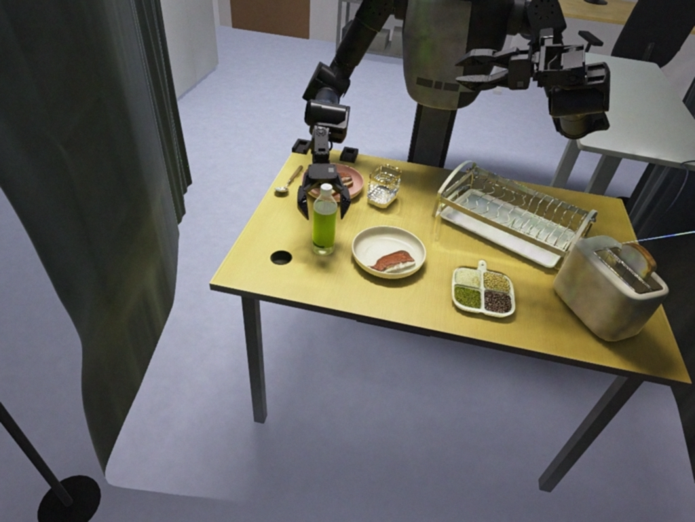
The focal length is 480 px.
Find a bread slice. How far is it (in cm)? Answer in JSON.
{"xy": [646, 267], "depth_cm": 113.0}
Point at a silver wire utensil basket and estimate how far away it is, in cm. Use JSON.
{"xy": [377, 195], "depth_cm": 159.3}
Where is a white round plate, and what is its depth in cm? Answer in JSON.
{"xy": [363, 247], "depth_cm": 140.2}
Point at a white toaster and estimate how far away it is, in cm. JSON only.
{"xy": [616, 316], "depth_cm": 113.8}
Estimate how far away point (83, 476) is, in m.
1.589
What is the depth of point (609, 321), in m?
1.158
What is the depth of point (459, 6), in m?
1.318
